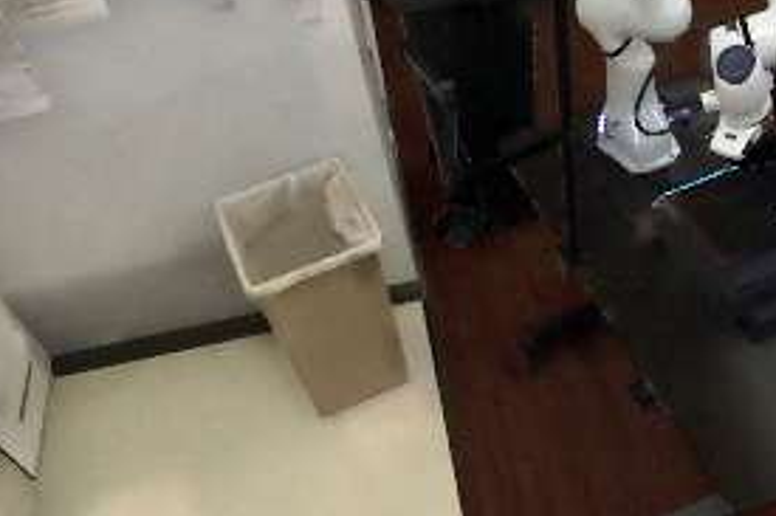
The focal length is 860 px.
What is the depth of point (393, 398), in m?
2.811
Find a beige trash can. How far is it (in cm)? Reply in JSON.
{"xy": [325, 334], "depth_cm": 249.5}
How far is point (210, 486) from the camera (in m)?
2.696
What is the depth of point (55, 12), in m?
2.055
